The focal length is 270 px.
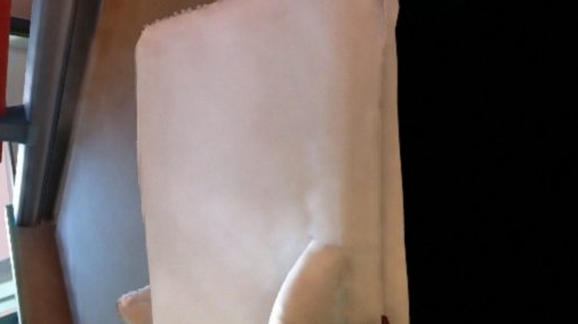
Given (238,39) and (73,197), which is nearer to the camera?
(238,39)

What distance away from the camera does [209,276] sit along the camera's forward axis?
0.272ft

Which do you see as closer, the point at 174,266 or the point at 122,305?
the point at 174,266

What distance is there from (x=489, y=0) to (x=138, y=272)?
0.439 metres

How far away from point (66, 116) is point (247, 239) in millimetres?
645

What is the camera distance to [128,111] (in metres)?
0.382

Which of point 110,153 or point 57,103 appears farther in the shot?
point 57,103

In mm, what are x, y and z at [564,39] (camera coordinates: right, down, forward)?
(94, -42, 74)

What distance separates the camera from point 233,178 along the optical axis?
0.227 ft

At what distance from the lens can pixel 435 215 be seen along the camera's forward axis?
114mm

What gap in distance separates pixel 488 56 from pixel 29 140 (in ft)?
2.409

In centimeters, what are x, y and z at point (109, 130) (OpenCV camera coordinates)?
(-24.6, -5.1, 44.1)

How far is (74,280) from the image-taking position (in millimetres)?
643

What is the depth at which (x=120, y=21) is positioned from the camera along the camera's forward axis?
15.03 inches

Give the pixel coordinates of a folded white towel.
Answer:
[283,150]

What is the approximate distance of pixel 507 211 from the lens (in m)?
0.094

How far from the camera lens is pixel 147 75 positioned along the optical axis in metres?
0.088

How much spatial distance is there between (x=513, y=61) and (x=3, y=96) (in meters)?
0.714
